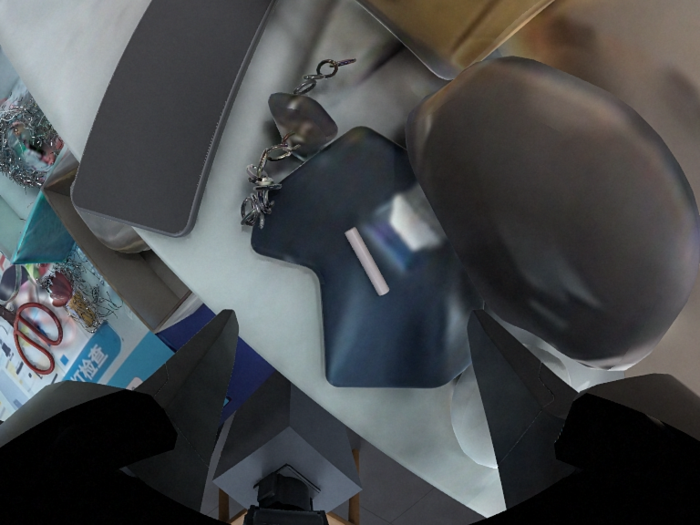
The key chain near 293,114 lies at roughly 5.4 inches from the camera.
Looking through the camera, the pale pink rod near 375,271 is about 6.1 inches away.
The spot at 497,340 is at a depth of 4.0 inches.
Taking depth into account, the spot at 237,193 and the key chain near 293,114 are 2.0 inches apart.
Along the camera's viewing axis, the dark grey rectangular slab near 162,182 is 5.8 inches out.
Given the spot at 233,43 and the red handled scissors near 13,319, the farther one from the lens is the red handled scissors near 13,319.
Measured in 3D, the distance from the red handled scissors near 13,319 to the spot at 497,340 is 21.3 inches.
